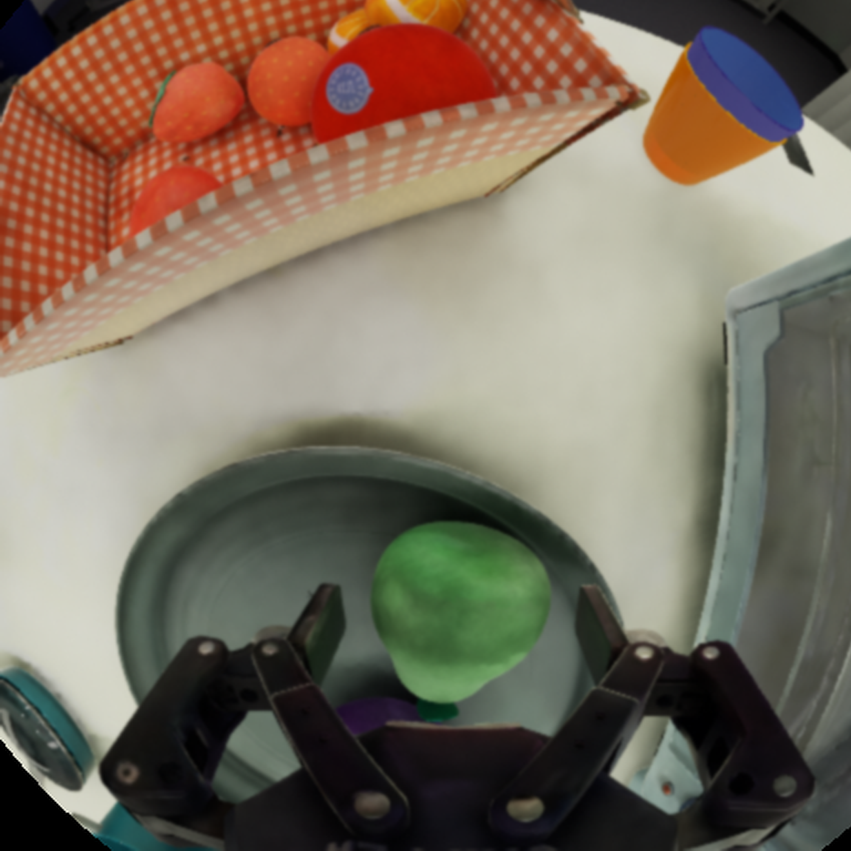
In the wrist camera image, pointing straight at pixel (636,172) requires the gripper to move up.
In the pointing direction, the distance still to close between the jaws and the orange cup at (689,110) is 1.3 in.
In its own frame, the gripper should go toward the orange cup at (689,110) by 4.8 in right and 8.9 in up.
In the wrist camera view, aligning the jaws with pixel (77,412) takes a move of 8.6 in left and 2.5 in up.
